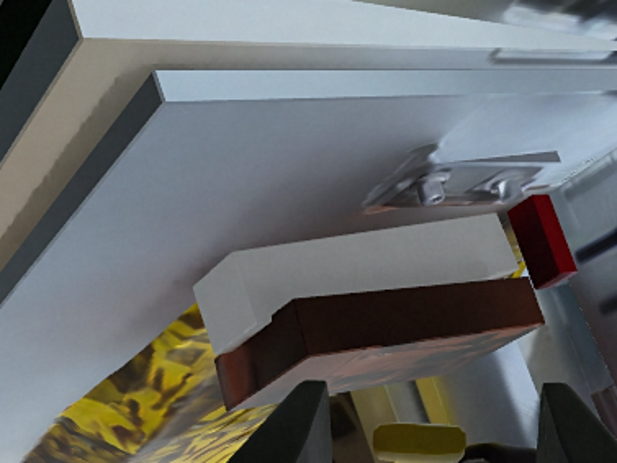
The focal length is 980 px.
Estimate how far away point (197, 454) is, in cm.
42.9
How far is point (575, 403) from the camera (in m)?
0.10
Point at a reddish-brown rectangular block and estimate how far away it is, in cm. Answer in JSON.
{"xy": [318, 347], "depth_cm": 24.9}
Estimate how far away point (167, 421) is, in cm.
36.2
